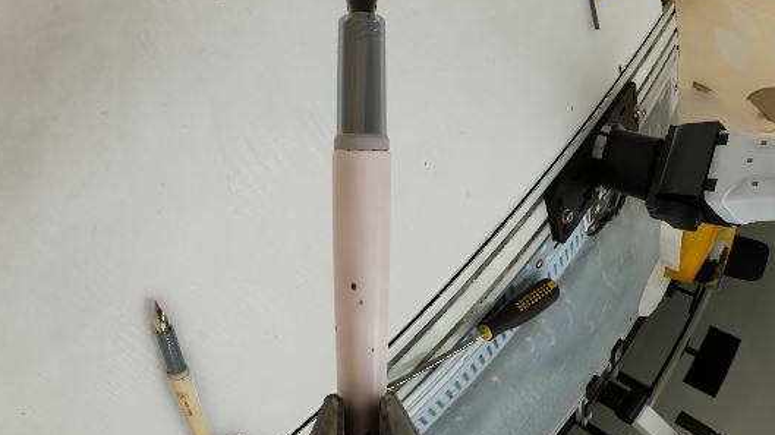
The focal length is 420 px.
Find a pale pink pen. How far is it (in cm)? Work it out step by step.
Position in the image: (350, 279)
Edges: (332, 215), (391, 215)
Size in the image = 391 − 332 = 59 px
Real size ≈ 1.2 cm
Distance = focal length × real size / size in the image = 420 × 1.2 / 59 = 8.5 cm
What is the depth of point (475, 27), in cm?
24.3
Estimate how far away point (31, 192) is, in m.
0.133
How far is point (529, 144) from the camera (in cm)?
30.9
